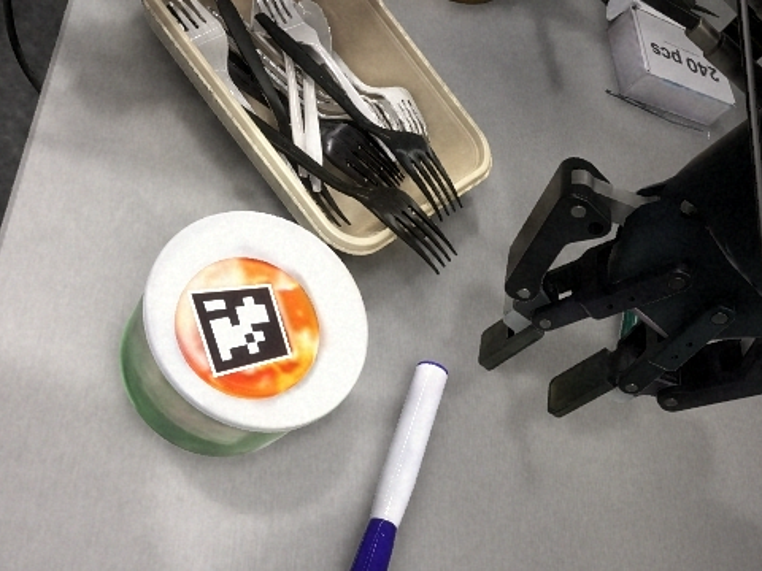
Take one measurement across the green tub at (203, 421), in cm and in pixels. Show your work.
True size ≈ 11.6 cm
Edges: (125, 388), (349, 272)
Apparent size = √((349 − 125)² + (388 − 272)²) = 252 px
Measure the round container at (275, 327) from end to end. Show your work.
True size ≈ 6.3 cm
Edges: (246, 256), (246, 399)
Apparent size = 399 − 256 = 143 px
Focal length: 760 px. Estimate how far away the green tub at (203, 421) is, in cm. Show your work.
Distance from the camera = focal length × true size / apparent size = 760 × 11.6 / 252 = 35.0 cm
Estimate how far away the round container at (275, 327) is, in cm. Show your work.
Distance from the camera = focal length × true size / apparent size = 760 × 6.3 / 143 = 33.5 cm
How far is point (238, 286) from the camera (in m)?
0.328
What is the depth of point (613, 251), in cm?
31.0
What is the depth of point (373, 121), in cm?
47.8
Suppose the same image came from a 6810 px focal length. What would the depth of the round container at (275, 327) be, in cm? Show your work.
Distance from the camera = focal length × true size / apparent size = 6810 × 6.3 / 143 = 300.0 cm
